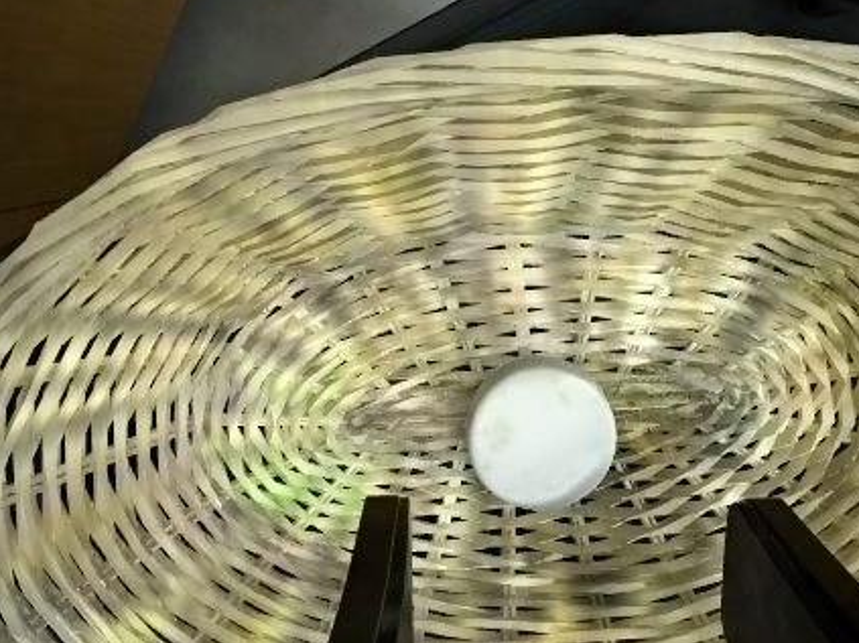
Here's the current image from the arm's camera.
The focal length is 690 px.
lateral correction for the beige woven basket at [740, 100]: right
the point at [70, 418] offset left or right of the fingertips: left 93 millimetres
fingertips to the point at [344, 187]: left 37 millimetres, then up 51 millimetres, then forward 35 millimetres
